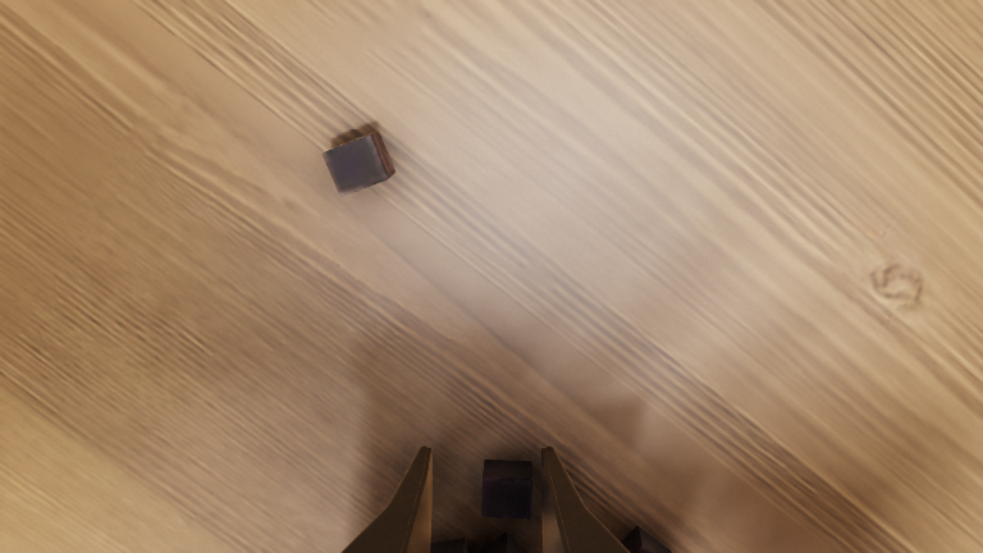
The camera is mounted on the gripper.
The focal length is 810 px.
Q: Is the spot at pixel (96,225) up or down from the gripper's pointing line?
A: Up.
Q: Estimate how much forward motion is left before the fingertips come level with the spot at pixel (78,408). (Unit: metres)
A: 0.008 metres.
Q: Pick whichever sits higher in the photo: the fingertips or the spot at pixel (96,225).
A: The spot at pixel (96,225).
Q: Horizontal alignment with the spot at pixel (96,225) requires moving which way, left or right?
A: Left.
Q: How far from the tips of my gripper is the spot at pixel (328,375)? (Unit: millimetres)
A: 46 millimetres.
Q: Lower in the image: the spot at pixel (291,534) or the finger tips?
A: The spot at pixel (291,534).
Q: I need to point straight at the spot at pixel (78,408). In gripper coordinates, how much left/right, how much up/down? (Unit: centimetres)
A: 10.4 centimetres to the left; 1.2 centimetres up.
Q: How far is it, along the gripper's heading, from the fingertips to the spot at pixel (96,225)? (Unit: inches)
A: 0.3 inches.
